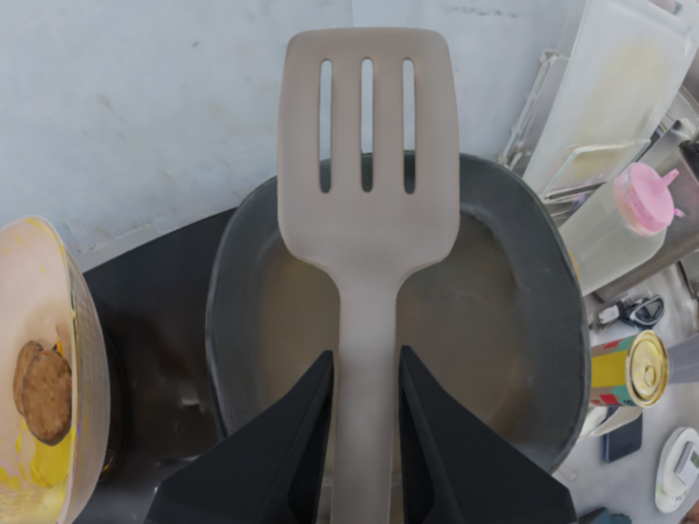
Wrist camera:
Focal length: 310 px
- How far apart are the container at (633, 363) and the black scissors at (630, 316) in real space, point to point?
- 19.8 centimeters
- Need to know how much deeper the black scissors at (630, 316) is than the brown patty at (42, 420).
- 15.1 centimeters
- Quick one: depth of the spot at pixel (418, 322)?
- 21.4 centimeters
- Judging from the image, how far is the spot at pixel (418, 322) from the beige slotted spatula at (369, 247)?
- 10.8 centimeters
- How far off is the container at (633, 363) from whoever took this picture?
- 17.8 centimeters
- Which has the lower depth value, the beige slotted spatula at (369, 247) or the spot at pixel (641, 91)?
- the beige slotted spatula at (369, 247)
